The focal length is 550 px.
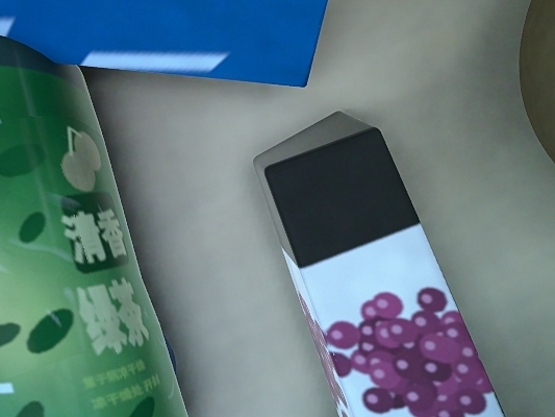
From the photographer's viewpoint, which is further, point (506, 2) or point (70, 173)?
point (506, 2)

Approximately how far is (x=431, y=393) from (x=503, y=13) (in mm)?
164

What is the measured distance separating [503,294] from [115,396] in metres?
0.153

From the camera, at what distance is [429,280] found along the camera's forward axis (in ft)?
0.570

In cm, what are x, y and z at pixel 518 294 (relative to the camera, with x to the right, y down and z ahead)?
(9.7, 3.5, 22.1)

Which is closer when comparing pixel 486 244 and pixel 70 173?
pixel 70 173

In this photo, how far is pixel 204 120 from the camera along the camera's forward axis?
0.754ft

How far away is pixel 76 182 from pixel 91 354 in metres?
0.053

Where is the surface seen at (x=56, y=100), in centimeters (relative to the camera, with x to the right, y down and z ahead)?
(-7.0, -3.4, 17.6)

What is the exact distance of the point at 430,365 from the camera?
171mm

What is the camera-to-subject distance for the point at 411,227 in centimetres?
17.6

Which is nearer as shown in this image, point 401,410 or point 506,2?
point 401,410

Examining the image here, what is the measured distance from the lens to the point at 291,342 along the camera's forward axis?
21.9cm

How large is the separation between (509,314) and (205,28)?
160mm

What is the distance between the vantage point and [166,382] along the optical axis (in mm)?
181

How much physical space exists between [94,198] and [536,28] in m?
0.136

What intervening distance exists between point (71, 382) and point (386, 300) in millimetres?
96

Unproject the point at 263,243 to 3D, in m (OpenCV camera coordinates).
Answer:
(-0.005, 0.014, 0.223)

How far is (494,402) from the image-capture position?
0.555 ft

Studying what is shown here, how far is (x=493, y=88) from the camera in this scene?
0.759 ft

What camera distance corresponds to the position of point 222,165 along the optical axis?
227mm
